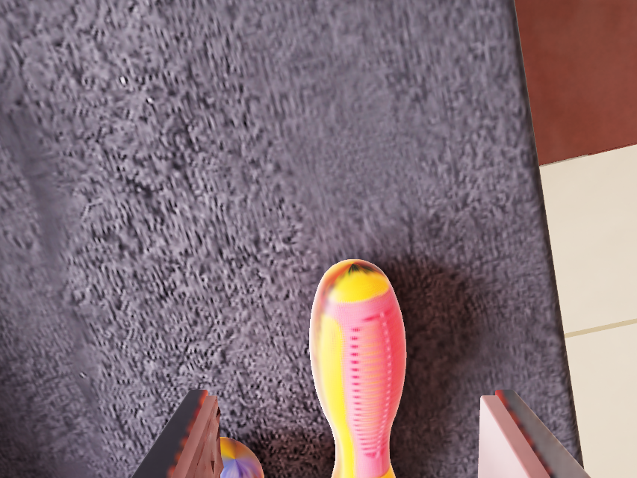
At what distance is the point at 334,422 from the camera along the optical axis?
204 millimetres

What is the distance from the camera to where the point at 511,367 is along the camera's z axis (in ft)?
0.716

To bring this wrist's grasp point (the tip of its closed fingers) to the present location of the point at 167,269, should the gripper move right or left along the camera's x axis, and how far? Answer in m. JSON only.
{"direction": "left", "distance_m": 0.046}

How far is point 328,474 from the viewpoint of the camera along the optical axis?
0.780ft

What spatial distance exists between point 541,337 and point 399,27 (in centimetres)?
9.5

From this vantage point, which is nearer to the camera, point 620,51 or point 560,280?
point 620,51

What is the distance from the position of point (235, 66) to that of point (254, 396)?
9.6 cm

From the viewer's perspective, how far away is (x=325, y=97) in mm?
184

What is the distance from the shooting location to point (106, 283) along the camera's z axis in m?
0.208

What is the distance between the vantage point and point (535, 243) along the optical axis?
0.201 meters

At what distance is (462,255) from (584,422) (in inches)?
42.66

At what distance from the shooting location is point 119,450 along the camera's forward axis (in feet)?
0.769

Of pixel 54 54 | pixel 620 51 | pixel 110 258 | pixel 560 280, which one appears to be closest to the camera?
pixel 54 54

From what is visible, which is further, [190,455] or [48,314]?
[48,314]

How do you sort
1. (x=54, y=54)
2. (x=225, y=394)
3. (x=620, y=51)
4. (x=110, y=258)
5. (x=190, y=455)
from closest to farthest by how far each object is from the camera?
(x=190, y=455) < (x=54, y=54) < (x=110, y=258) < (x=225, y=394) < (x=620, y=51)

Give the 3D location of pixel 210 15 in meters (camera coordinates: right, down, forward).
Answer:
(-0.024, -0.051, 0.176)

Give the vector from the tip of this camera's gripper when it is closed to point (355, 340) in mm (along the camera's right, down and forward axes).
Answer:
(3, -15, 41)

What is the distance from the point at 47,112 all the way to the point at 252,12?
0.056 metres

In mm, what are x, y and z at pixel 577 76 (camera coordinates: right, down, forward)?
(210, -132, 628)

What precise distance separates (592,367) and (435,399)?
0.996 meters

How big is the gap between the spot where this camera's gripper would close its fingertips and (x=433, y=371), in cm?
7.9

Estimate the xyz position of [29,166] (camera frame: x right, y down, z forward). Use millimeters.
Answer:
(-72, -18, 194)

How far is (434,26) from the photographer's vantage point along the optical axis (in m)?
0.176

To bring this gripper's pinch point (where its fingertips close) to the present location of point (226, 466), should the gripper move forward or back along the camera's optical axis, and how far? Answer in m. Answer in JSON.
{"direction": "forward", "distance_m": 0.061}

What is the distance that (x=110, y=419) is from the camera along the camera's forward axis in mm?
229

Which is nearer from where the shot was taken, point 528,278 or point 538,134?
point 528,278

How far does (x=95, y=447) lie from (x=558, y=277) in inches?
36.53
